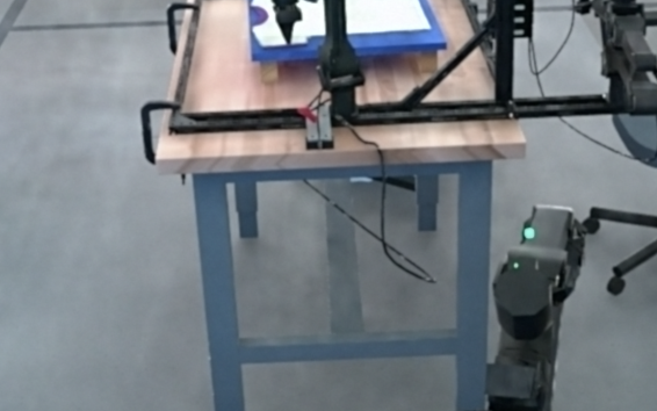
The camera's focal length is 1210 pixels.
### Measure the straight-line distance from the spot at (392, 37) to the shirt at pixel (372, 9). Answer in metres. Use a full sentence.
The estimated distance from the shirt at pixel (372, 9) to the spot at (392, 37) is 0.20 metres.

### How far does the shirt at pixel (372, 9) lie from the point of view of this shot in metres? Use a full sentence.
From the lens, the shirt at pixel (372, 9) is about 3.06 metres away.

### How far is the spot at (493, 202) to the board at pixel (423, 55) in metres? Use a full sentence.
The estimated distance from the board at pixel (423, 55) to the spot at (493, 202) is 1.31 metres.

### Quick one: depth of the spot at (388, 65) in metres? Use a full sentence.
The spot at (388, 65) has a depth from the camera of 2.96 metres.

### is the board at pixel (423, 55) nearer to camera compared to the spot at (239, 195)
yep

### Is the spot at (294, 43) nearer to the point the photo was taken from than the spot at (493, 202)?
yep

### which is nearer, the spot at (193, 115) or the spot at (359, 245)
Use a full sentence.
In this photo, of the spot at (193, 115) and the spot at (359, 245), the one closer to the camera is the spot at (193, 115).

